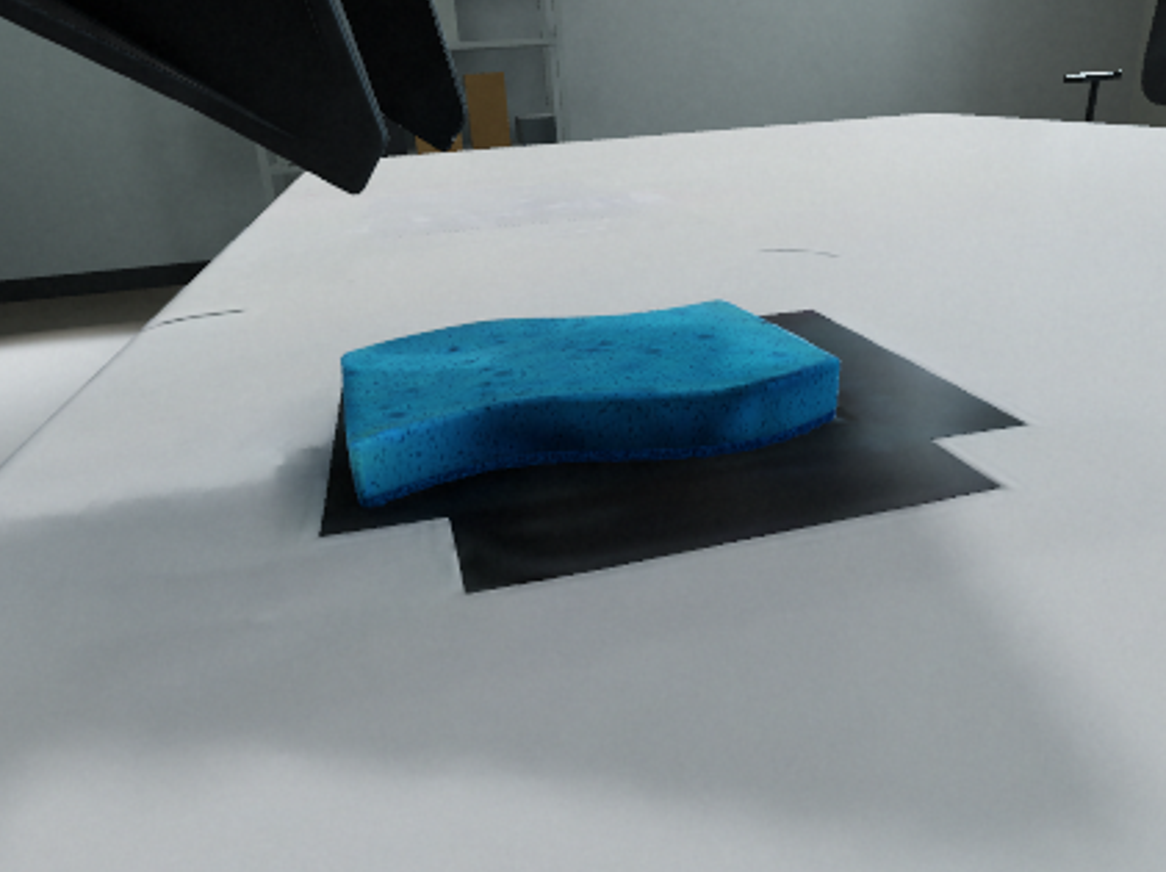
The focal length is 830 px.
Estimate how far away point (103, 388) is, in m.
0.251
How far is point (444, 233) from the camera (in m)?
0.465
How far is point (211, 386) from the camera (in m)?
0.248
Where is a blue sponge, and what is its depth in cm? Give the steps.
Location: (710, 377)
Edge pixels: (346, 425), (827, 354)
Span in pixels = √((827 − 346)² + (425 − 354)²) = 486 px
Physical span ≈ 10.9 cm
Depth = focal length × physical span ÷ span in pixels = 830 × 10.9 ÷ 486 = 18.6 cm
